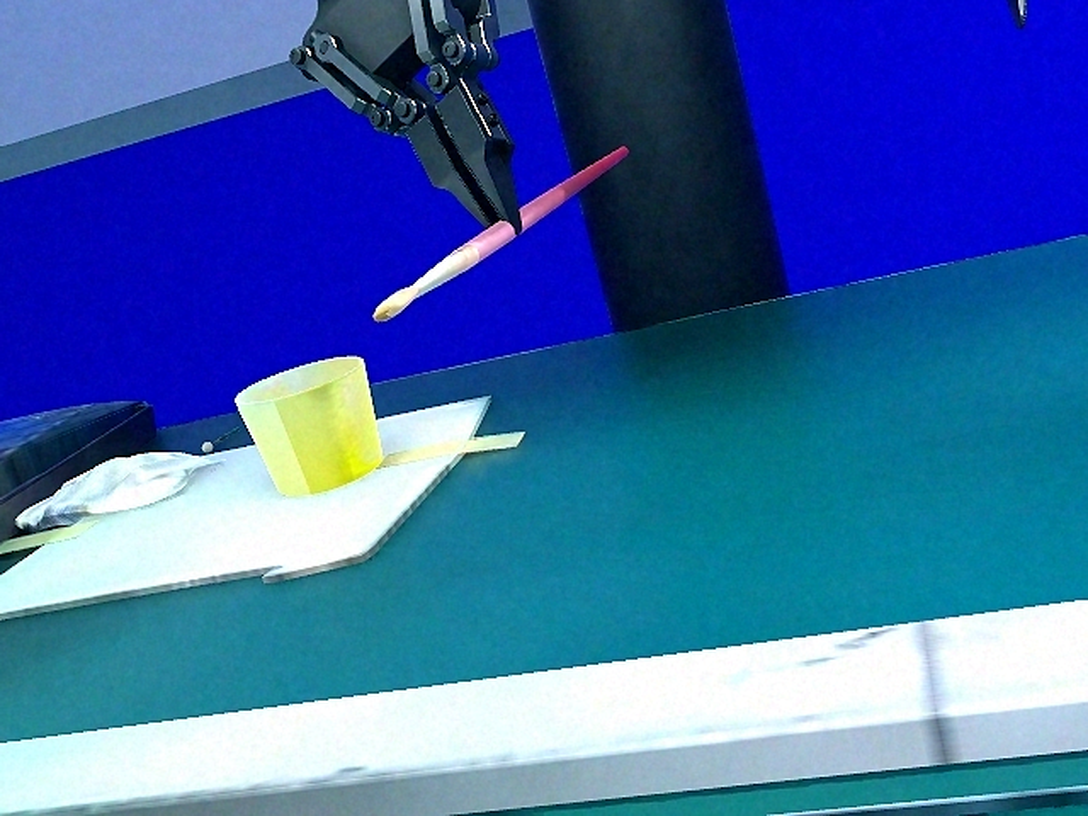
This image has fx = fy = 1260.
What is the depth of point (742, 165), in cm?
83.1
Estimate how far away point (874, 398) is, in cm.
50.3
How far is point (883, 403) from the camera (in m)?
0.49
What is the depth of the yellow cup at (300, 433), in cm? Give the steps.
Real span ~ 5.6 cm
Edge pixels: (257, 448), (373, 409)
Span in the image = sqrt((373 - 257)**2 + (448 - 409)**2) = 122 px
Depth = focal length * real span / span in the image = 1260 * 5.6 / 122 = 57.8 cm
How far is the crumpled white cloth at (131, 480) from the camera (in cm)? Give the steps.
Real span ~ 10.2 cm
Edge pixels: (23, 510), (208, 460)
Span in the image = sqrt((208 - 23)**2 + (510 - 460)**2) = 192 px
Depth = focal length * real span / span in the image = 1260 * 10.2 / 192 = 66.9 cm
